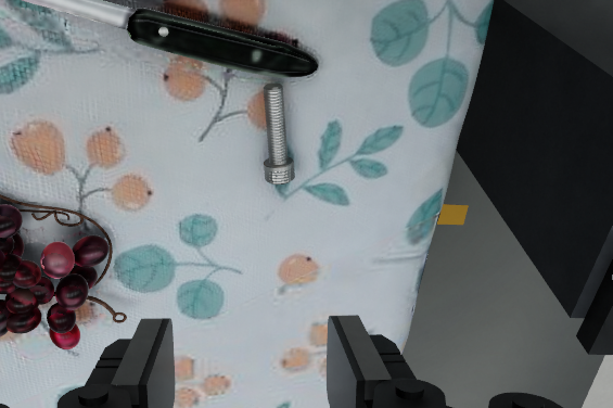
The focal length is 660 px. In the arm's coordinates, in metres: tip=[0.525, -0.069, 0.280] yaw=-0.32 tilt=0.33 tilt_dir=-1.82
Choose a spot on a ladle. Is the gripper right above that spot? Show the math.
Ladle: pixel (247, 55)
Spot straight below the gripper: (235, 72)
Gap right in the image: about 0.006 m
Gap up in the image: about 0.011 m
Image right, in the arm's axes = (cos(yaw), sin(yaw)) = (cos(-0.32), sin(-0.32)) = (0.949, -0.315)
Image up, in the arm's axes = (-sin(yaw), cos(yaw)) = (0.315, 0.949)
Move = gap right * image right + gap up * image up = 0.006 * (0.949, -0.315) + 0.011 * (0.315, 0.949) = (0.009, 0.009) m
Goal = tip + move = (0.525, -0.069) + (0.009, 0.009) = (0.534, -0.060) m
Length of the move = sqrt(0.009^2 + 0.009^2) = 0.013 m
Lined up (within 0.02 m)? 0.013 < 0.02, so yes
